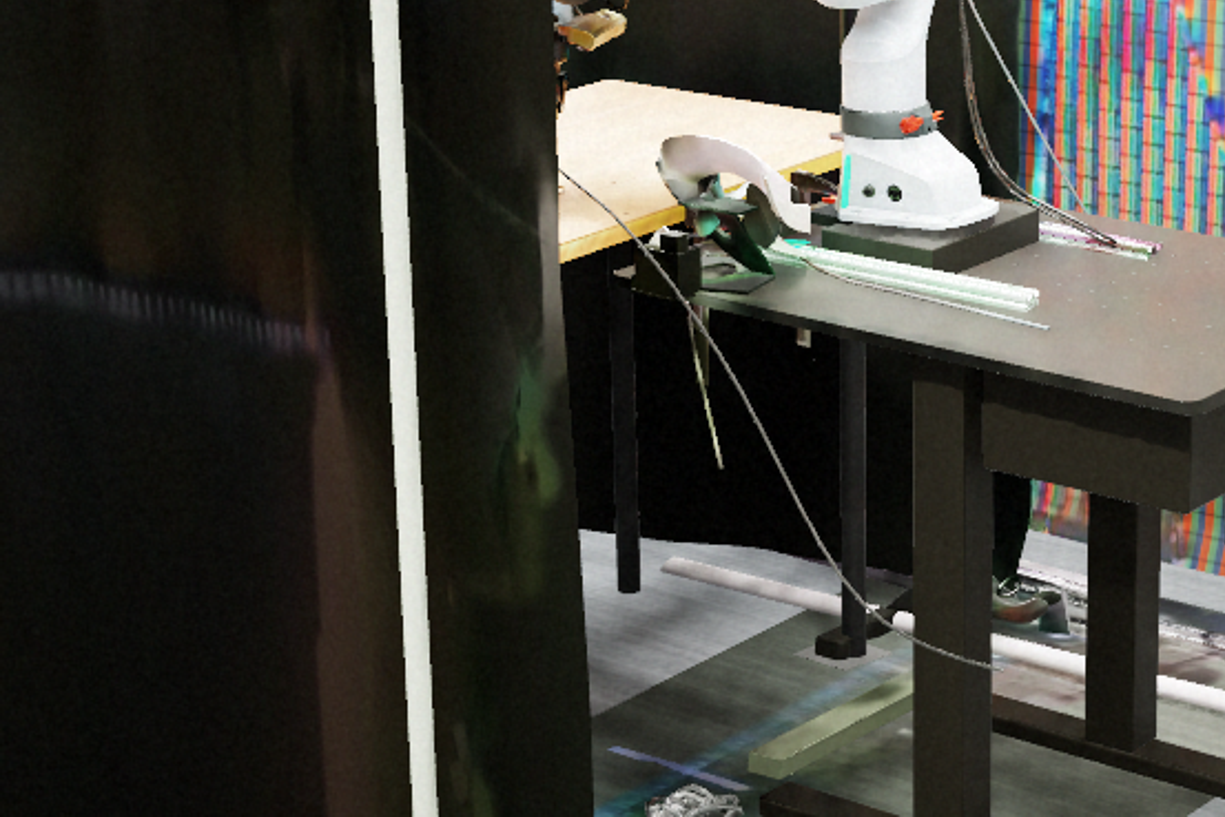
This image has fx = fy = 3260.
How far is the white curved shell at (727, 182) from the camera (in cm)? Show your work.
Real span ≈ 22.2 cm
Edges: (660, 145), (810, 230)
Span in pixels = sqrt((810 - 660)^2 + (230 - 145)^2) = 172 px
Distance = focal length * real span / span in pixels = 3260 * 22.2 / 172 = 420.8 cm
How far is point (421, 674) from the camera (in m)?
3.98
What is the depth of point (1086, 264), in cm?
427.5
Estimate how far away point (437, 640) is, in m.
4.08
